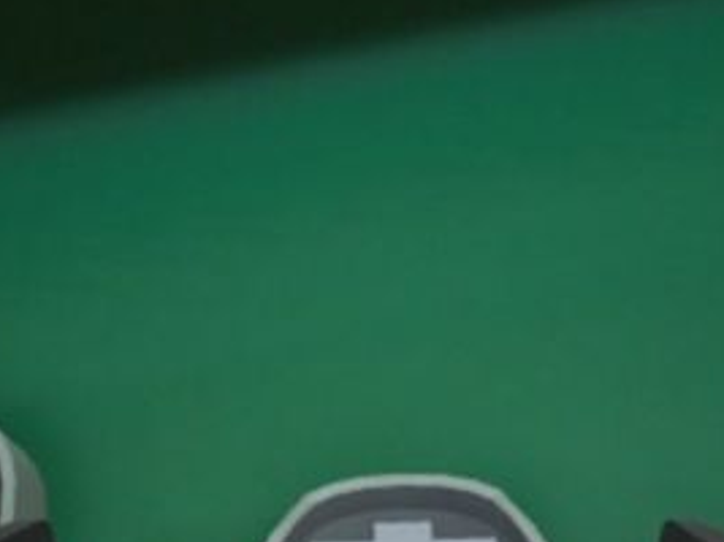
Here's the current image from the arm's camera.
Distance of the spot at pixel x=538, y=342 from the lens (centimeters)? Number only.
10.6
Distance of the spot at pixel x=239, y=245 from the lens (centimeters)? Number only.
11.4
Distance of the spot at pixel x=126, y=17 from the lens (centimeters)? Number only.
13.3
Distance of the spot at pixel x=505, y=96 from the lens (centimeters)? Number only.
12.4
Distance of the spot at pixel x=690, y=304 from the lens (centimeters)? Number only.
10.7
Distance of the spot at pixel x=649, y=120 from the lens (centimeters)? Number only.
12.1
